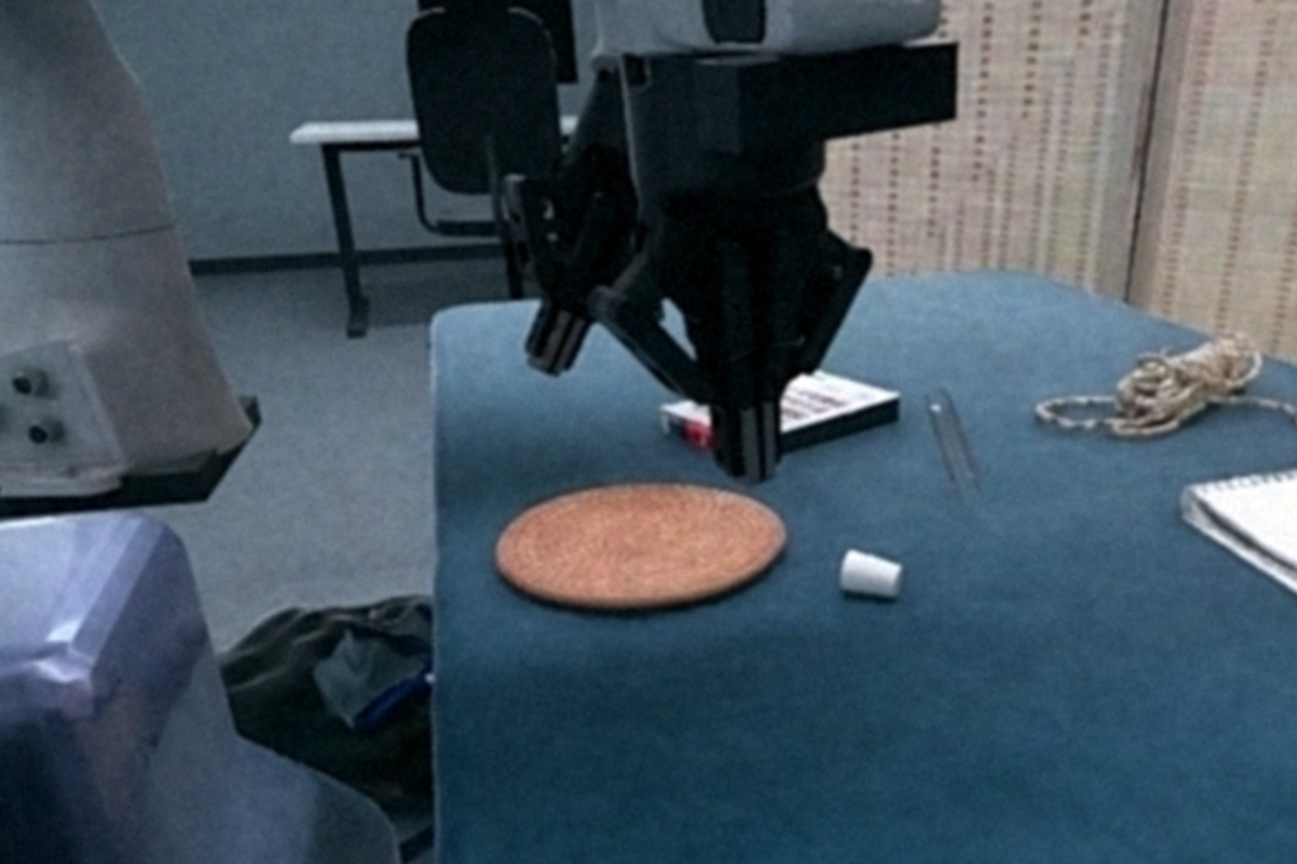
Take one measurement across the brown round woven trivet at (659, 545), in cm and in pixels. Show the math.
Actual span ≈ 15.4 cm
Edges: (498, 545), (783, 545)
Apparent span = 783 − 498 = 285 px
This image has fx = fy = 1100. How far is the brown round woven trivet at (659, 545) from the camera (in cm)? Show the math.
Depth = focal length × actual span / apparent span = 1100 × 15.4 / 285 = 59.4 cm
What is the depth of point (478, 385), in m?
0.917
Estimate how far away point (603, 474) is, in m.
0.718
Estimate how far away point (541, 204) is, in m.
0.621
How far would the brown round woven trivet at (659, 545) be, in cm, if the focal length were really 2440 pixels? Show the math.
Depth = focal length × actual span / apparent span = 2440 × 15.4 / 285 = 131.8 cm
